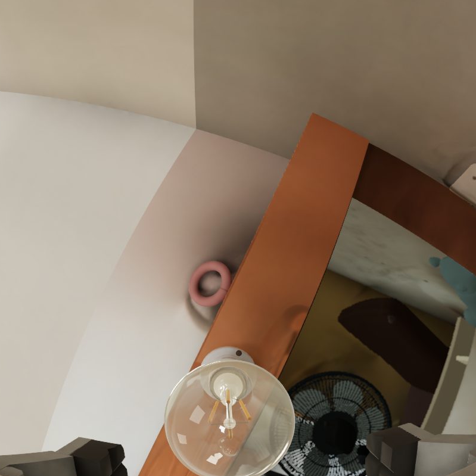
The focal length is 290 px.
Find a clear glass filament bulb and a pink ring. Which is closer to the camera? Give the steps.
Clear glass filament bulb: at (231, 425), depth ≈ 10.0 cm
Pink ring: at (195, 287), depth ≈ 36.4 cm
Compare the depths: 10.0 < 36.4
Answer: clear glass filament bulb
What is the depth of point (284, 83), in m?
0.295
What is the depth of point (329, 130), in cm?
31.4
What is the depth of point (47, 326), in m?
0.369
